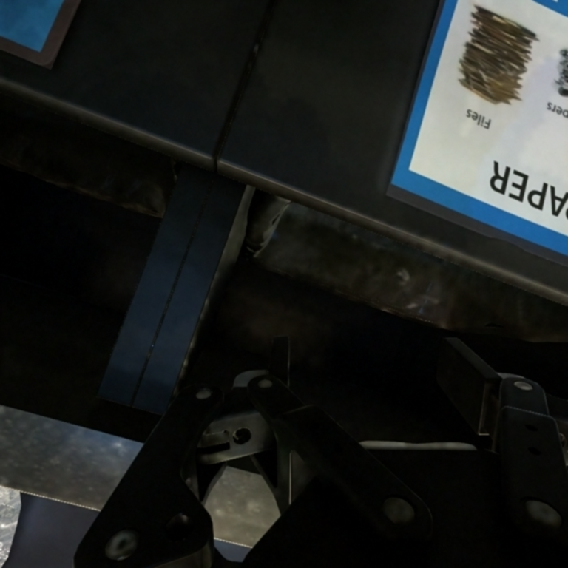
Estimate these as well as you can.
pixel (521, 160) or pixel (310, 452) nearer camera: Pixel (310, 452)
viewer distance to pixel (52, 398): 18.8 cm
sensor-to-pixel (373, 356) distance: 83.9 cm
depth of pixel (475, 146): 22.3 cm
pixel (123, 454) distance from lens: 16.8 cm
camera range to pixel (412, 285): 64.6 cm
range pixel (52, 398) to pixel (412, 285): 57.8 cm
